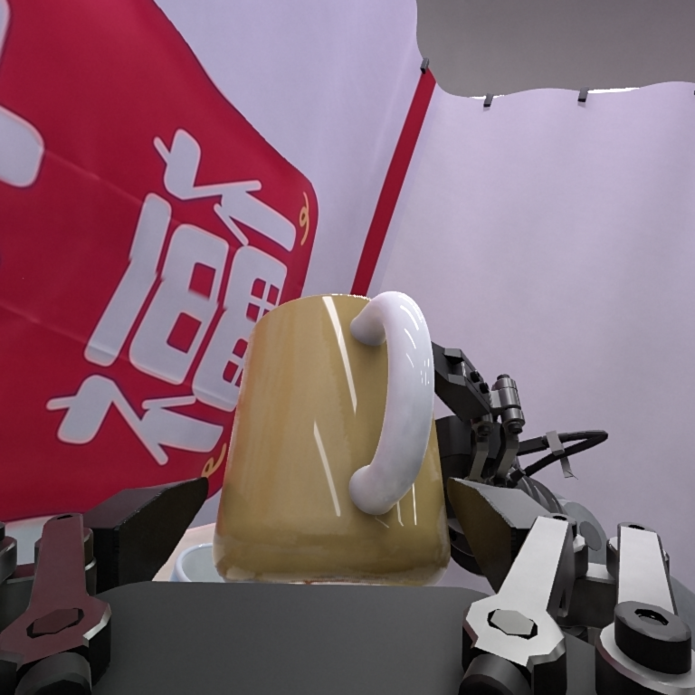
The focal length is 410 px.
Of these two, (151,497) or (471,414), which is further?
(471,414)

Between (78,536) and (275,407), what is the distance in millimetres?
76

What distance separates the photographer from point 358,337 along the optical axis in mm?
153

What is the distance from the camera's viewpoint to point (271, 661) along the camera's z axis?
0.163 feet

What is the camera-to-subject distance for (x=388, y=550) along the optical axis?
11.6cm

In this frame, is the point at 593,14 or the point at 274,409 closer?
the point at 274,409

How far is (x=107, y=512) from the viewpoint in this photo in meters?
0.100

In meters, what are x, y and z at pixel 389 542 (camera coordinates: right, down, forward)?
(0.012, 0.055, 0.117)

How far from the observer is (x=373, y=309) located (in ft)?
0.450

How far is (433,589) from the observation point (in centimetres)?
6.5

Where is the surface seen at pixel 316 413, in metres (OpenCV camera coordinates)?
(-0.010, 0.022, 0.135)

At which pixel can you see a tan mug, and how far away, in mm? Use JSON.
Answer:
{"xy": [305, 510], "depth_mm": 118}

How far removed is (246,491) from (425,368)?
0.069 m

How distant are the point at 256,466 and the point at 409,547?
0.053m

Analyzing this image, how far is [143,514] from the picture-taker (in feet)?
0.338

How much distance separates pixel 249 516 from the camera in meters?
0.123

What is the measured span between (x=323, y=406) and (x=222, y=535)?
51 mm

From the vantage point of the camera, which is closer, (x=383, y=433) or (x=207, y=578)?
(x=383, y=433)
